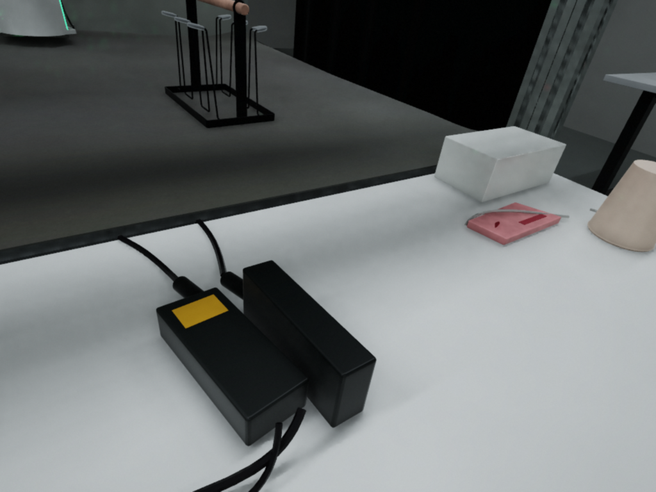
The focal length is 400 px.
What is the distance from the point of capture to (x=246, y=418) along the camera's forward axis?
0.22m

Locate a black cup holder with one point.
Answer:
(239, 4)

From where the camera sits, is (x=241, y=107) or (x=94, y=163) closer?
(x=94, y=163)

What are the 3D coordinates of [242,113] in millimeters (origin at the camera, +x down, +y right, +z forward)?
(-227, -146, 682)

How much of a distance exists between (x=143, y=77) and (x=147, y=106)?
21.9 centimetres

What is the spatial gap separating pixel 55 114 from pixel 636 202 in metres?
0.83

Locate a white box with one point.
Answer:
(466, 167)

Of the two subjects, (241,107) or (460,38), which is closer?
(241,107)

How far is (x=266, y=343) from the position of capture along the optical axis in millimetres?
267

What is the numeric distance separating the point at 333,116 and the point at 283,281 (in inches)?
22.92

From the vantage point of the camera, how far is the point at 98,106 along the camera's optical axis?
688mm

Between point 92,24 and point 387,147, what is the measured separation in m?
1.17

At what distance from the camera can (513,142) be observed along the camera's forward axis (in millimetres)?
582

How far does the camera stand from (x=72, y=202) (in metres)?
0.42

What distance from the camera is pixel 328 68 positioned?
1262mm

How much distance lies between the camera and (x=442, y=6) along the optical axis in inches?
34.24

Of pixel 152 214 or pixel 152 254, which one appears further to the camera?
pixel 152 214

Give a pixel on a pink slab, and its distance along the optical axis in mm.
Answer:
(501, 223), 484 mm

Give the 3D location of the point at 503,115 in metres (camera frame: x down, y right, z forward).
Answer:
(-0.269, 0.363, 0.822)

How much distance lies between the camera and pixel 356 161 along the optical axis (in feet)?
2.00
